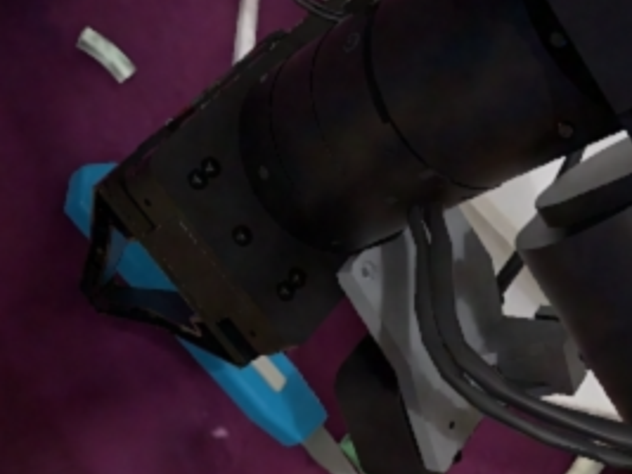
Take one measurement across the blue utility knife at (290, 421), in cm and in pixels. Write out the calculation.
Real span ≈ 2.2 cm
Endpoints: (274, 436), (317, 398)
Apparent span = √((317 - 274)² + (436 - 398)²) = 57 px
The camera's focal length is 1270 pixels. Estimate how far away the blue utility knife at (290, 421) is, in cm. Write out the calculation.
Depth = focal length × real span / apparent span = 1270 × 2.2 / 57 = 49.0 cm
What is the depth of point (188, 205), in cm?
32.8
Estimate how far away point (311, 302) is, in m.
0.34
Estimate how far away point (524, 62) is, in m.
0.27
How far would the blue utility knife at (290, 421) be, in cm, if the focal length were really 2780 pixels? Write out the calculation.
Depth = focal length × real span / apparent span = 2780 × 2.2 / 57 = 107.3 cm
